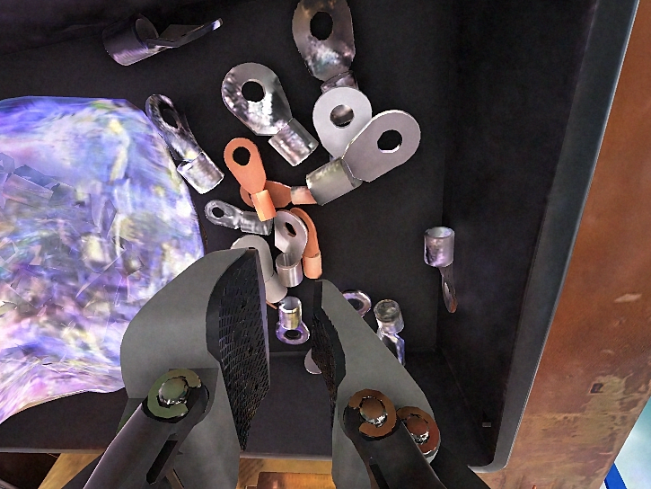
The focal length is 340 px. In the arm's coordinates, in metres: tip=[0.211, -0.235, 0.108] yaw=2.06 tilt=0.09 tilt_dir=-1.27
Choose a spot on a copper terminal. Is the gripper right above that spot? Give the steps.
Copper terminal: at (253, 184)
Spot straight below the gripper: (306, 201)
Error right in the picture ~ -0.022 m
Error up in the picture ~ 0.013 m
Picture right, in the arm's axes = (cos(yaw), sin(yaw)) = (cos(2.06), sin(2.06)) = (-0.470, 0.883)
Picture up, in the arm's axes = (-sin(yaw), cos(yaw)) = (-0.883, -0.470)
Move = error right * picture right + error up * picture up = -0.022 * (-0.470, 0.883) + 0.013 * (-0.883, -0.470) = (-0.001, -0.026) m
Target = tip + move = (0.211, -0.235) + (-0.001, -0.026) = (0.210, -0.261) m
Length of the move = sqrt((-0.001)**2 + (-0.026)**2) = 0.026 m
Lined up (within 0.02 m)? 0.026 >= 0.02, so no
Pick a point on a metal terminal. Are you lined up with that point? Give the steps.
Metal terminal: at (125, 48)
Spot straight below the gripper: (306, 201)
Error right in the picture ~ -0.062 m
Error up in the picture ~ 0.068 m
Picture right, in the arm's axes = (cos(yaw), sin(yaw)) = (cos(2.06), sin(2.06)) = (-0.470, 0.883)
Picture up, in the arm's axes = (-sin(yaw), cos(yaw)) = (-0.883, -0.470)
Move = error right * picture right + error up * picture up = -0.062 * (-0.470, 0.883) + 0.068 * (-0.883, -0.470) = (-0.031, -0.087) m
Target = tip + move = (0.211, -0.235) + (-0.031, -0.087) = (0.180, -0.322) m
Length of the move = sqrt((-0.031)**2 + (-0.087)**2) = 0.092 m
Lined up (within 0.02 m)? 0.092 >= 0.02, so no
